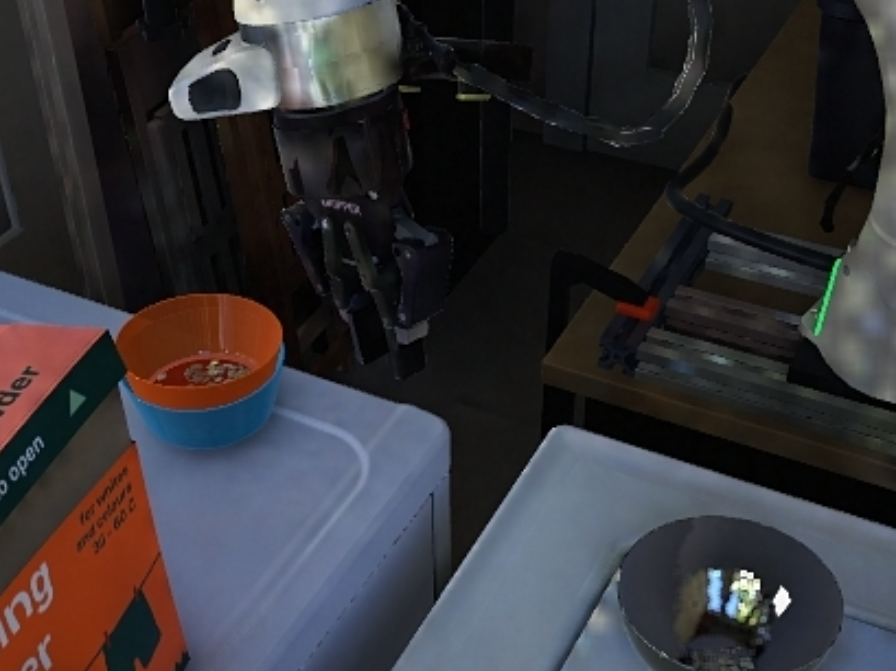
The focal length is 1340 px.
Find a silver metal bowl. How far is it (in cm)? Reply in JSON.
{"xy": [710, 564], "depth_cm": 80.2}
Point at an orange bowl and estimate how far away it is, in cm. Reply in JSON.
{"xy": [211, 336], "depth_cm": 100.4}
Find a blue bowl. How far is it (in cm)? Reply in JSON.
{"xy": [209, 424], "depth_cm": 92.2}
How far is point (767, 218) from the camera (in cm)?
145.6
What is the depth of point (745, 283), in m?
1.372
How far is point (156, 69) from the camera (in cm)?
181.3
